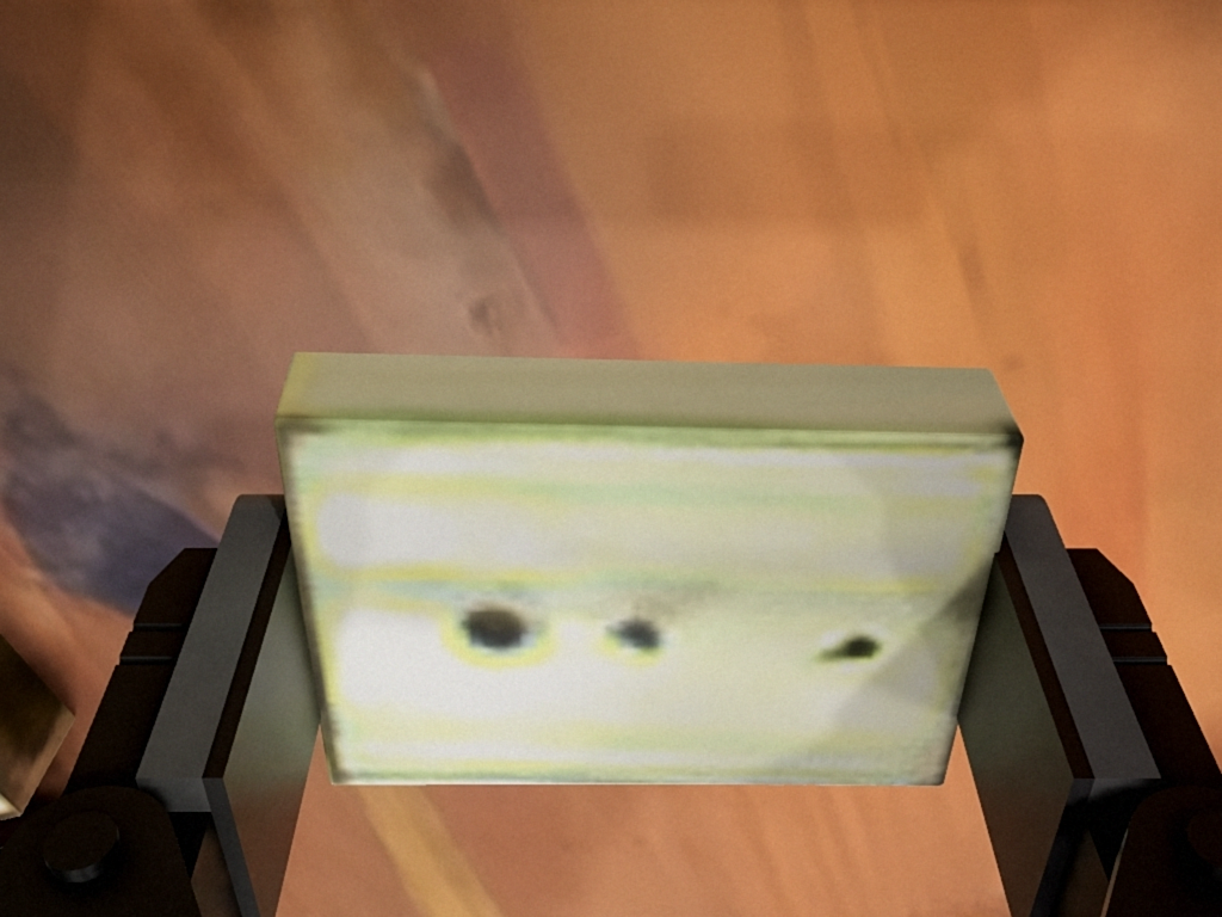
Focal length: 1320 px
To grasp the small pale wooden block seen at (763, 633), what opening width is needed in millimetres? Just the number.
64
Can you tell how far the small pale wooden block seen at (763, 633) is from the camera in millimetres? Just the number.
126
